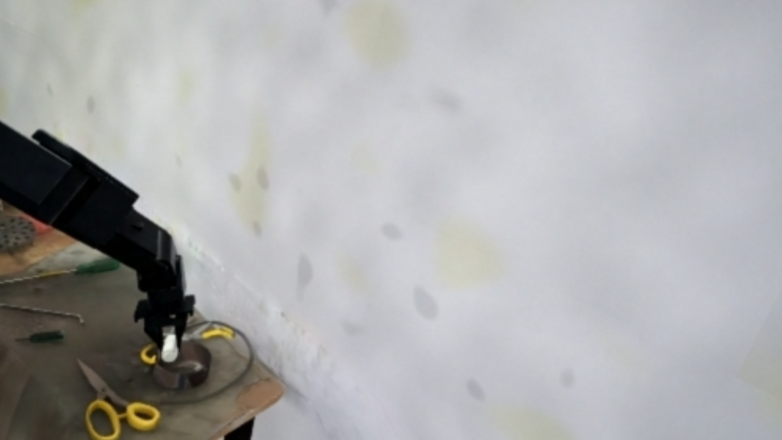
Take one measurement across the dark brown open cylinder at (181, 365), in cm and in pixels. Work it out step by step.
True span: about 11.8 cm
Edge pixels: (153, 365), (209, 365)
Span in pixels = 209 - 153 = 56 px
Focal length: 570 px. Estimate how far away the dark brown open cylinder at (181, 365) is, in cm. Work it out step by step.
Depth = focal length * true span / span in pixels = 570 * 11.8 / 56 = 120.1 cm
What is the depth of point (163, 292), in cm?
103.3
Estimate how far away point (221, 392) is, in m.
1.119
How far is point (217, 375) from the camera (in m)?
1.169
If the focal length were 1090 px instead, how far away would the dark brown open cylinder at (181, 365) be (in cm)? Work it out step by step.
Depth = focal length * true span / span in pixels = 1090 * 11.8 / 56 = 229.7 cm
